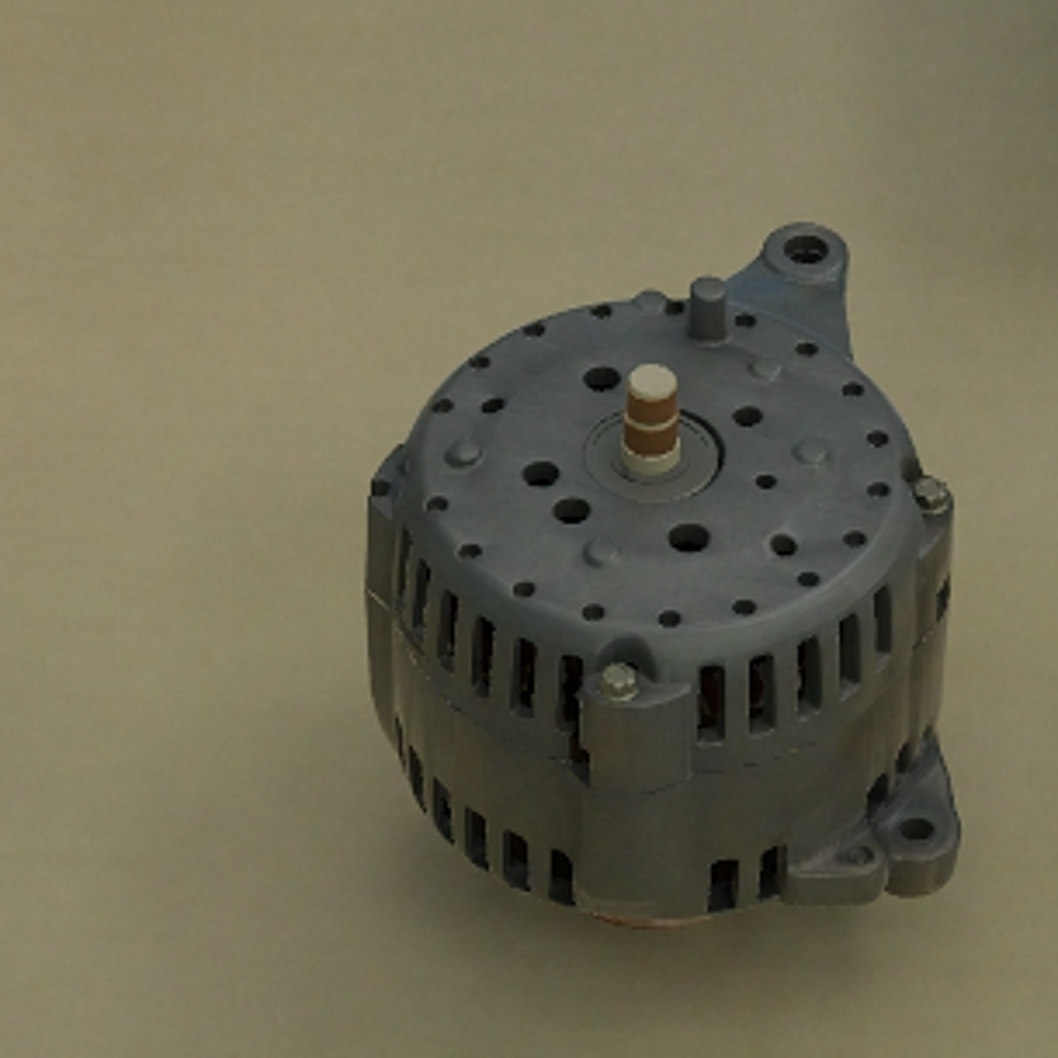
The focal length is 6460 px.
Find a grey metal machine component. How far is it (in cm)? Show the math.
Pixel: (820, 435)
Edge pixels: (406, 644), (908, 432)
Apparent size = √((908 − 406)² + (644 − 432)²) = 545 px
True size ≈ 13.5 cm
Depth = focal length × true size ÷ apparent size = 6460 × 13.5 ÷ 545 = 160.0 cm
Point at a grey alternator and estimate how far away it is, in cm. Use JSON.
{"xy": [868, 792], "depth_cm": 163.2}
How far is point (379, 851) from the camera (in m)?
1.696
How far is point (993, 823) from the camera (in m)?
1.698
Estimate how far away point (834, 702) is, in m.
1.582
